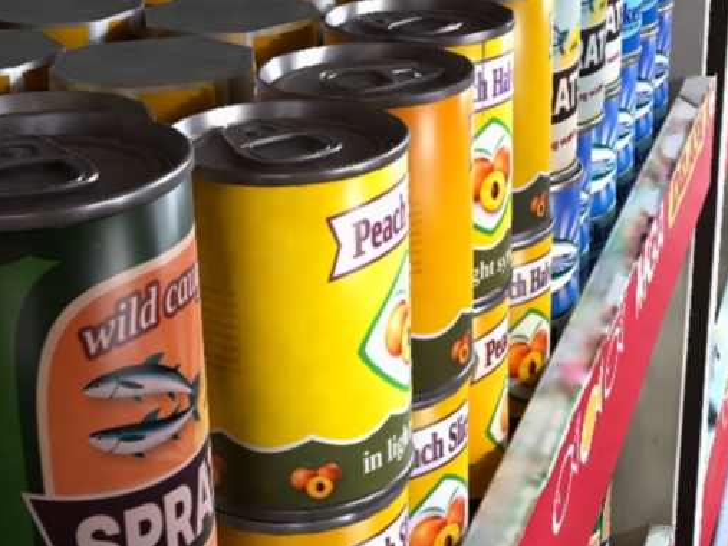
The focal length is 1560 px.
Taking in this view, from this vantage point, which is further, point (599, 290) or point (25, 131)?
point (599, 290)

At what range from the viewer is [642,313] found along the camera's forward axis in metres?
0.616

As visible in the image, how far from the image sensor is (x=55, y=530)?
9.62 inches

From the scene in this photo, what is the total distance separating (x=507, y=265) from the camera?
44.5cm

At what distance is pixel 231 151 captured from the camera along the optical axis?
0.332m

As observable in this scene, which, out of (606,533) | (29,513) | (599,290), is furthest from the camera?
(606,533)

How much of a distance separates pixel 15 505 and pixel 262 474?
94mm

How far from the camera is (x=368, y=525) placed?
341 millimetres

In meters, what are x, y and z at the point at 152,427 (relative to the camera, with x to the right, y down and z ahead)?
(-0.033, 0.024, 0.247)

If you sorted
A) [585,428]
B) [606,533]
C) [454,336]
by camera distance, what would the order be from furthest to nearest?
[606,533], [585,428], [454,336]

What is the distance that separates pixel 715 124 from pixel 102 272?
2.385ft

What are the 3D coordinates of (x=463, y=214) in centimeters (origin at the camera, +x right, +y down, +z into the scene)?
(2.4, -1.4, 37.7)

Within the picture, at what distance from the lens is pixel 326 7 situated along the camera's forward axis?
0.475m

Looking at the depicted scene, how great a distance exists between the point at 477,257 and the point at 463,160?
0.211 feet

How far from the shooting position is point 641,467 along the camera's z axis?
0.927 m

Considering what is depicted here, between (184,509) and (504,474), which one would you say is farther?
(504,474)

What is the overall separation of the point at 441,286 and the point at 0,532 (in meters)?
0.157

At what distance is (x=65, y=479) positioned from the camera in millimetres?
241

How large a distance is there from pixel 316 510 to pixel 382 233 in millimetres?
62

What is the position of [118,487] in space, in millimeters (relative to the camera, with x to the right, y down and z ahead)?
(-39, 34, 246)

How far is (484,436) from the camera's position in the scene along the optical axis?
456mm

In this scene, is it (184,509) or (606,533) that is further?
(606,533)

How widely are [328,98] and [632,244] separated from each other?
0.278 m
